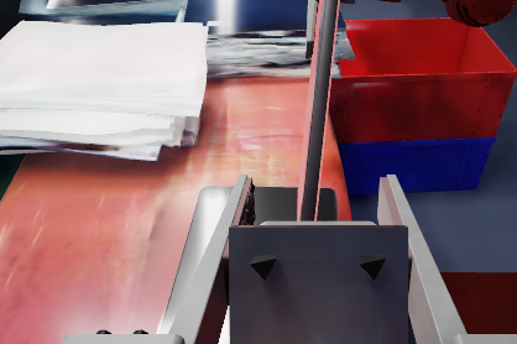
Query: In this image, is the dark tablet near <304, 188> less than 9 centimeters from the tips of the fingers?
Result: Yes.
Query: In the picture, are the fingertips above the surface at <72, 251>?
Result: Yes.
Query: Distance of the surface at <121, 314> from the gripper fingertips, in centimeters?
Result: 36.5
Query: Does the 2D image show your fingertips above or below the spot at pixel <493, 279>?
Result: Above.
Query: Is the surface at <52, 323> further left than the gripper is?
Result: Yes.
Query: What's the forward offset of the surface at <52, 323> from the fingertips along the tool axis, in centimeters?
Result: 17.6
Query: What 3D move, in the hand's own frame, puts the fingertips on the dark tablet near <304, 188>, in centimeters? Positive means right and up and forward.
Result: (-0.7, -2.1, 4.7)
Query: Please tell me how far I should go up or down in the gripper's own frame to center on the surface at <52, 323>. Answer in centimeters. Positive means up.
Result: -24.4
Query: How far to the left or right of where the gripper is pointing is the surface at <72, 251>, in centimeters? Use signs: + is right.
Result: -28.3
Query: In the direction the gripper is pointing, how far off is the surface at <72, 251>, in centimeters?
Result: 26.3
